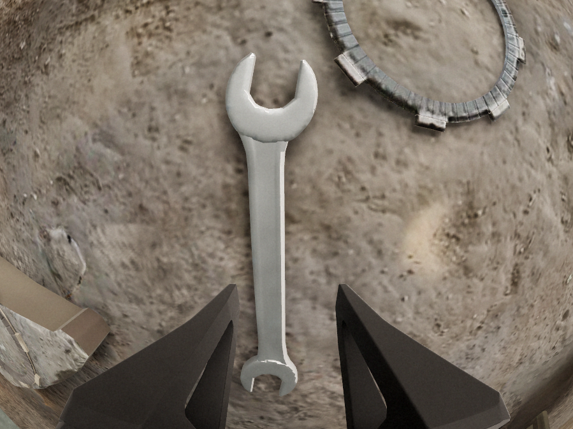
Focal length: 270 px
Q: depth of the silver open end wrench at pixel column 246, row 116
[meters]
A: Approximately 0.12 meters
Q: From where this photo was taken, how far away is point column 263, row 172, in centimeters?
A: Approximately 12 centimeters
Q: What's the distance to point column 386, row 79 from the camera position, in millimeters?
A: Approximately 108 millimeters
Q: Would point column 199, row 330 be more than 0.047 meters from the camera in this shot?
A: Yes
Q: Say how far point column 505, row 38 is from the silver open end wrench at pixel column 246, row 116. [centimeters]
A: Approximately 15 centimeters
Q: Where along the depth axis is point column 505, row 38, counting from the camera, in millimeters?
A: Approximately 95 millimeters
